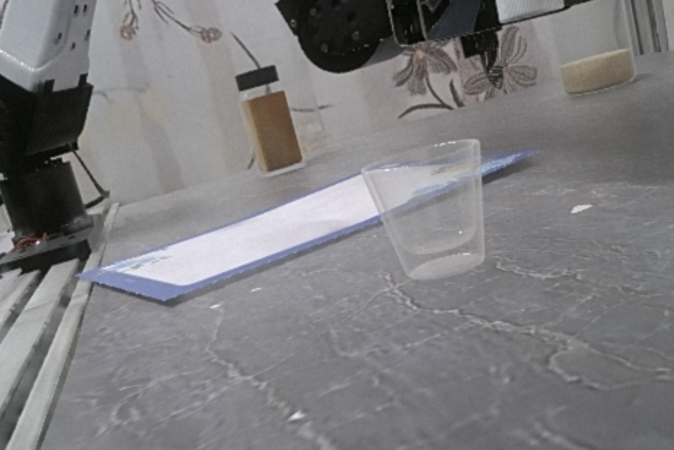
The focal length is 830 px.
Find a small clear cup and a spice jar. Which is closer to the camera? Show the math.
Small clear cup: pixel (410, 200), depth ≈ 29.8 cm
Spice jar: pixel (258, 106), depth ≈ 83.0 cm
Depths: 29.8 < 83.0
Closer to the camera: small clear cup
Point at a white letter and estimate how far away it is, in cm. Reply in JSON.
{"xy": [154, 277], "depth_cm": 45.7}
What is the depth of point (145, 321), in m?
0.375
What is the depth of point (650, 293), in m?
0.237
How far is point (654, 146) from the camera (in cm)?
44.6
